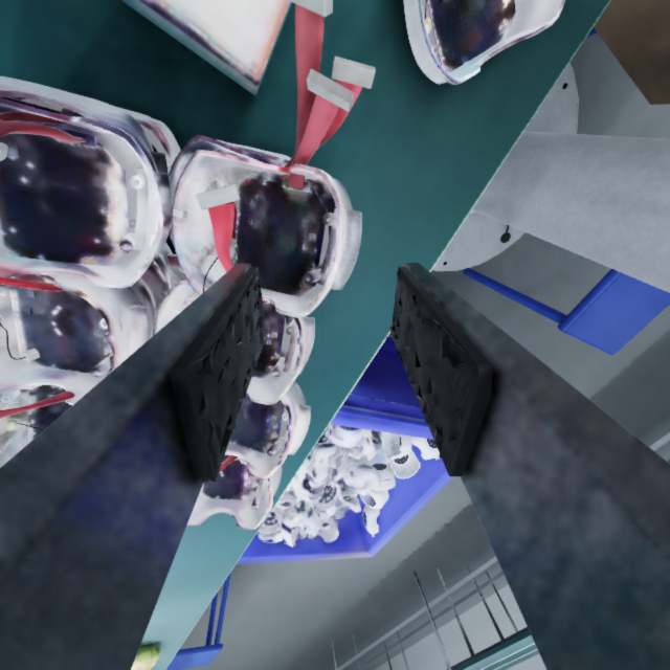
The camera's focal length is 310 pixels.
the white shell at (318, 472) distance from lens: 64.6 centimeters
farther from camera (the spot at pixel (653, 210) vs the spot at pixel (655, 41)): the spot at pixel (655, 41)
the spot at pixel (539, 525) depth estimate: 3.3 centimeters
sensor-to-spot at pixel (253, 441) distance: 24.2 centimeters
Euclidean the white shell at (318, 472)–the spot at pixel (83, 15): 67.0 centimeters
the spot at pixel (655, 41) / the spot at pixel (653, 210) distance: 41.0 centimeters
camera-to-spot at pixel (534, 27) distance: 18.1 centimeters
